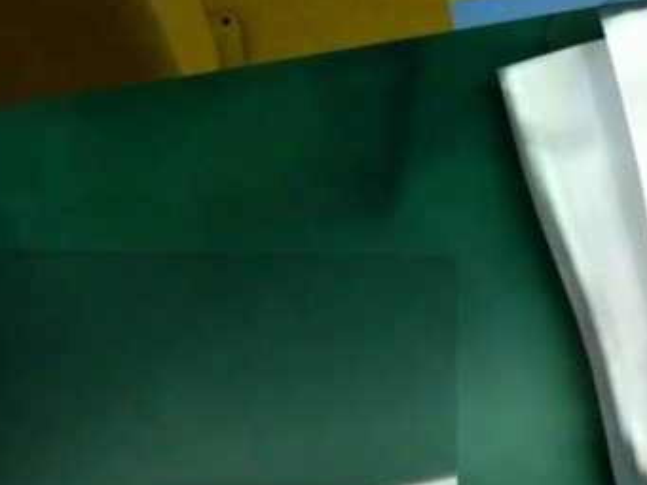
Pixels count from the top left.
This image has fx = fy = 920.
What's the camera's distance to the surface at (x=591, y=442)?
Along the camera's viewing axis, the surface at (x=591, y=442) is 229 mm out.
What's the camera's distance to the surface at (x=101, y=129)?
Along the camera's viewing axis, the surface at (x=101, y=129) is 257 mm out.
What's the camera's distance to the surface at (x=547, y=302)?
Along the camera's viewing axis, the surface at (x=547, y=302) is 239 mm out.
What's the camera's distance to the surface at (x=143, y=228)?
Along the camera's viewing axis, the surface at (x=143, y=228) is 249 mm out.
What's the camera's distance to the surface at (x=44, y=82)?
Along the camera's viewing axis, the surface at (x=44, y=82) is 433 mm out.
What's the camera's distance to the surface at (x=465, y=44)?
Along the camera's viewing axis, the surface at (x=465, y=44) is 259 mm out.
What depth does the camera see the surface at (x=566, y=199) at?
Seen from the camera, the surface at (x=566, y=199) lies at a depth of 234 mm.
